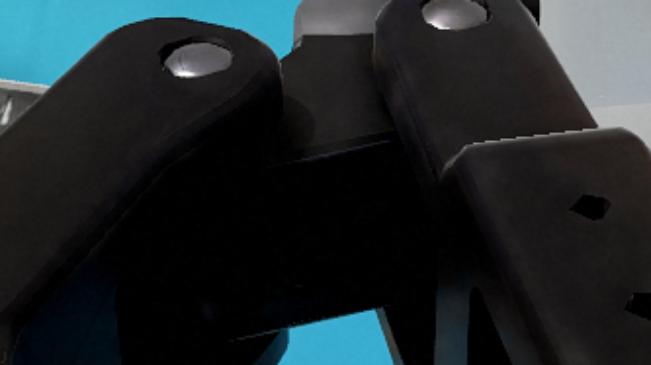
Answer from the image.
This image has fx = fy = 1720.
Looking through the camera, the surface at [431, 354] is about 12.7 centimeters away.
Subtracting the depth of the surface at [614, 297] from that of the surface at [247, 81] gives 2.6 centimeters.
The depth of the surface at [526, 18] is 12.3 centimeters.
The distance between the lens and the surface at [362, 268] is 12.5 centimeters.
From where the picture was taken, the surface at [231, 282] is about 12.3 centimeters away.
